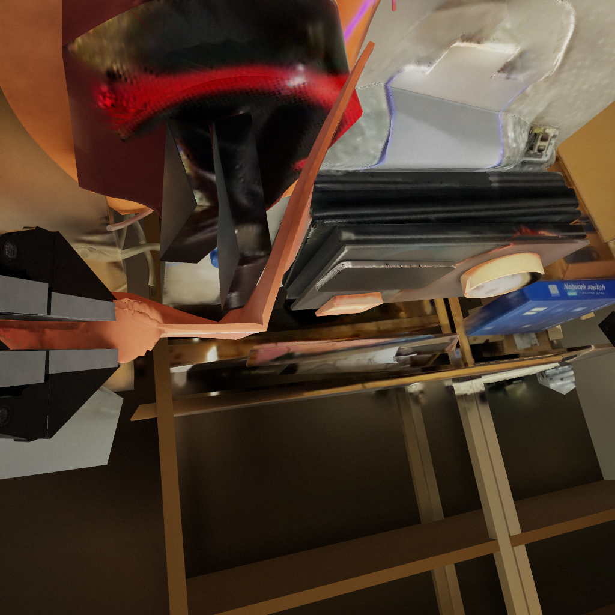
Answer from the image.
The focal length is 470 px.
**how far do I still have to push forward to be even with the dark angular block at (x=195, y=186)
Measure in centimetres.**
5.2cm

**how much do we shift the wrist sideways to center the fingers on the dark angular block at (x=195, y=186)
Measure in centimetres.**
Right: 2.1cm

**How far should the fingers shift up or down, in the wrist frame, to be in line with the dark angular block at (x=195, y=186), in centimetres?**
Up: 6.7cm

